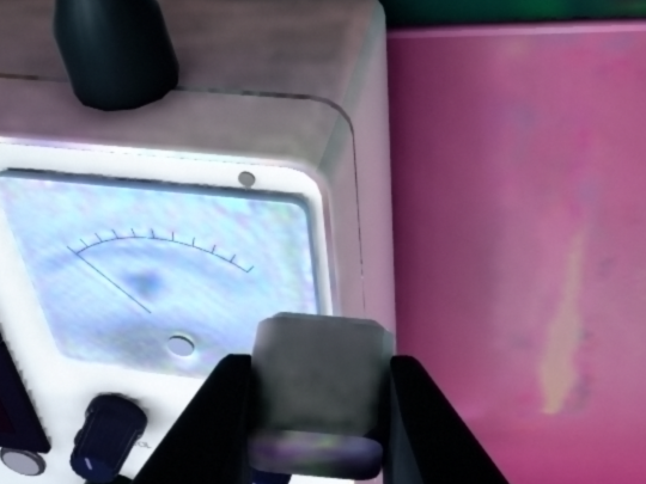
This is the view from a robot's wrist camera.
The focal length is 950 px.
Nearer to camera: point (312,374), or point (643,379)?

Point (312,374) is closer.

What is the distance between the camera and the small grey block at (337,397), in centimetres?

Its depth is about 10.0 centimeters.

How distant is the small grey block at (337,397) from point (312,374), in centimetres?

0.4 centimeters

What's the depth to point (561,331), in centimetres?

About 28.4 centimeters from the camera.

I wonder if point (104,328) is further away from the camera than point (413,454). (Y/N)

Y

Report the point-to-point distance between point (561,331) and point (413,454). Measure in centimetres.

The distance is about 21.1 centimeters.

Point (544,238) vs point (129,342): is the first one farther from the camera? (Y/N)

Y

